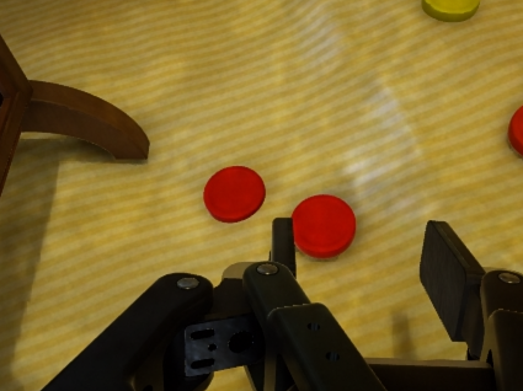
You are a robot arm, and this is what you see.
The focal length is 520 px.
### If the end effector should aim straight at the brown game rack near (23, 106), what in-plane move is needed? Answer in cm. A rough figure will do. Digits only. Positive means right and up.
-14, +3

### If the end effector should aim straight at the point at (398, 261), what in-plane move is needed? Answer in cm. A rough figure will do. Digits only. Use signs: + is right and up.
+3, -4

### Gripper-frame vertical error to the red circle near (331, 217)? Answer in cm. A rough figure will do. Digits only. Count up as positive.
-2

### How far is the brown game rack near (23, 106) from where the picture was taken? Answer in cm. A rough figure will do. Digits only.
24

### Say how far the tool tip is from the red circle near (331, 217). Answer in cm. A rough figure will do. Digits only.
8

